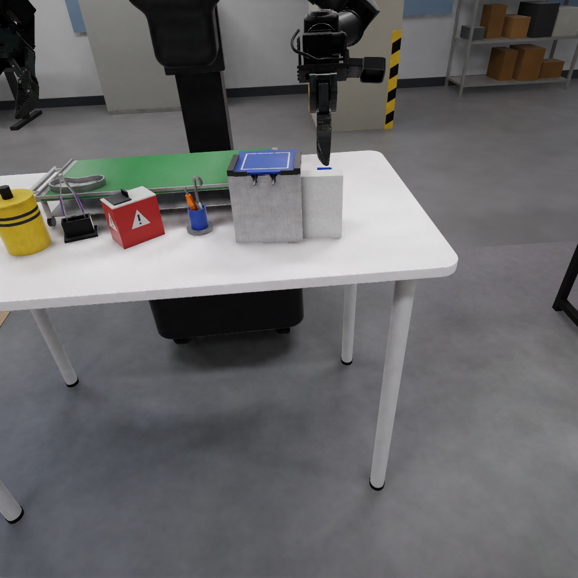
Q: The spot at <372, 479> nearer to the lens than the grey box-shaped container at <254, 208>? (yes/no)
A: no
Q: Give me the depth of the tub at <26, 227>. Report lengths in m. Answer in a sentence.
A: It's roughly 0.847 metres from the lens.
Q: I'm trying to figure out if the spot at <113, 389> or the blue cylindrical container at <200, 224> is closer to the camera. Which? Answer in a sentence.
A: Pretty sure it's the blue cylindrical container at <200, 224>.
Q: depth of the cover at <10, 197>
Report lengths in m. Tell me briefly.
A: Roughly 0.837 metres from the viewpoint.
Q: In this picture, how far from the camera is the spot at <183, 3>, in m? Answer in a sentence.
A: The camera is 1.164 metres from the spot at <183, 3>.
